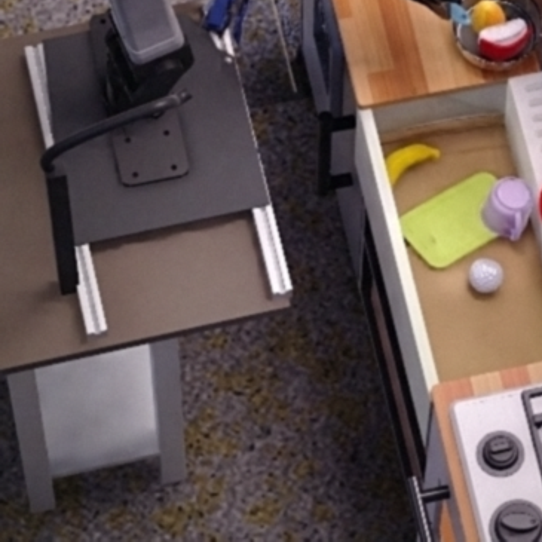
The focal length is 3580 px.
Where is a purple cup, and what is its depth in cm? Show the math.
Location: (505, 198)
Opposite edges: (494, 234), (522, 179)
Size in the image = sqrt((522 - 494)^2 + (234 - 179)^2) = 62 px
Physical size: about 6.7 cm
Depth = focal length * physical size / size in the image = 3580 * 6.7 / 62 = 386.9 cm
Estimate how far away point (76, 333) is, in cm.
363.0
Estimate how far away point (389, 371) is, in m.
4.168
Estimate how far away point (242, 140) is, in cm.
372.5
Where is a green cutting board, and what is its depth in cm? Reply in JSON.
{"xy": [456, 235], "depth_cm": 380.7}
